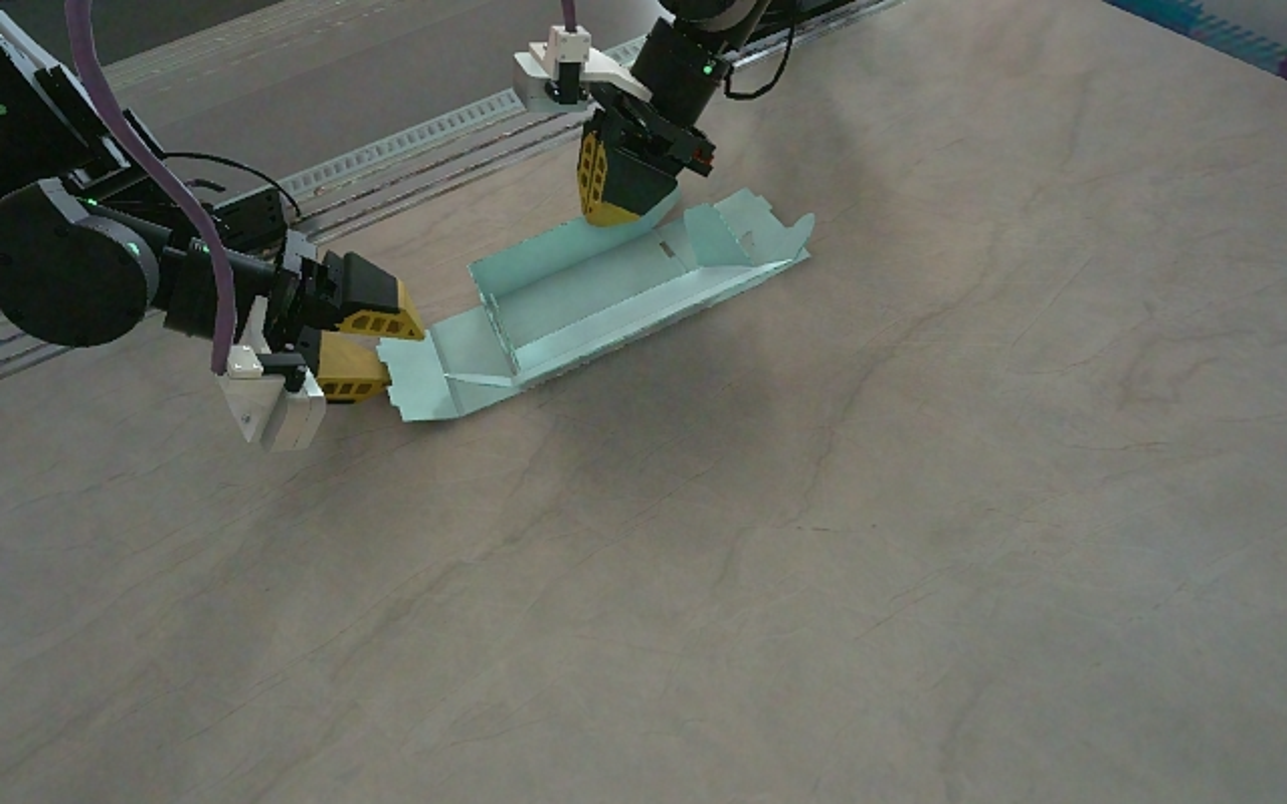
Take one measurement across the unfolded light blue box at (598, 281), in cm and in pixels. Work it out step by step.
True span ~ 31.5 cm
Edges: (390, 375), (771, 205)
Apparent span = sqrt((771 - 390)**2 + (375 - 205)**2) = 417 px
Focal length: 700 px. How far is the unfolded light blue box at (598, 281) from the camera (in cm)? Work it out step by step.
Distance = focal length * true span / apparent span = 700 * 31.5 / 417 = 52.9 cm
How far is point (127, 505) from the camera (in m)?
0.485
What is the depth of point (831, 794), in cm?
31.4
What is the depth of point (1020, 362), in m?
0.432
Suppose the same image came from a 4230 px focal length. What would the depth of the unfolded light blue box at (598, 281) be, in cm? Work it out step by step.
Distance = focal length * true span / apparent span = 4230 * 31.5 / 417 = 319.5 cm
